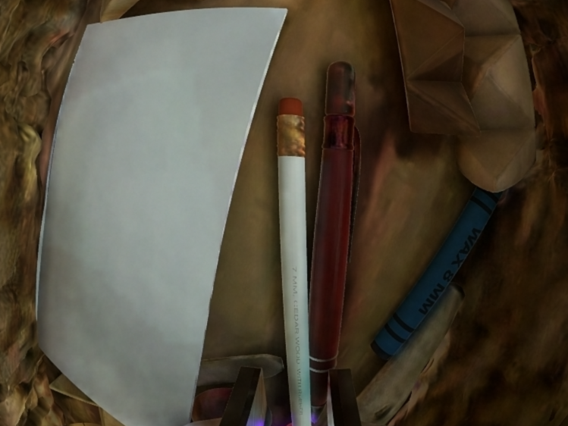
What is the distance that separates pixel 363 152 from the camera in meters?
0.09

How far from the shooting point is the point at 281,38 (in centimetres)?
7.6

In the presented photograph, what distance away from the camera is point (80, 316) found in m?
0.08

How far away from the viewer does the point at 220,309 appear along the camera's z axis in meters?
0.09

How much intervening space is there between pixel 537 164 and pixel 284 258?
0.09 meters

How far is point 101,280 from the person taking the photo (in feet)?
0.23

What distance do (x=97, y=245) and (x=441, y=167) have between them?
0.363ft

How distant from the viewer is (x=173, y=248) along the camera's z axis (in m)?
0.06

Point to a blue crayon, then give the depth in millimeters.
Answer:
[462,239], 88 millimeters

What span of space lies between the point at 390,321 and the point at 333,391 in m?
0.04

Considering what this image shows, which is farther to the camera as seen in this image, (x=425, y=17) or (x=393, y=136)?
(x=393, y=136)

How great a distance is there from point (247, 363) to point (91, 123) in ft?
0.30

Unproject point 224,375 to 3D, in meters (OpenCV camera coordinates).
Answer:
(-0.023, 0.061, 0.097)

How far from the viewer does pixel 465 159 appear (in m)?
0.08

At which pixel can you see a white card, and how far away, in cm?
(137,356), 6.9 cm

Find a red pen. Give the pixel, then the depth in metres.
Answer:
(323,294), 0.084 metres

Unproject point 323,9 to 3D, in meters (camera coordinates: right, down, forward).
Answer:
(0.011, -0.063, 0.075)

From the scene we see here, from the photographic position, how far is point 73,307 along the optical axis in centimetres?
7.7

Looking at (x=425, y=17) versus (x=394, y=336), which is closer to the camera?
(x=425, y=17)
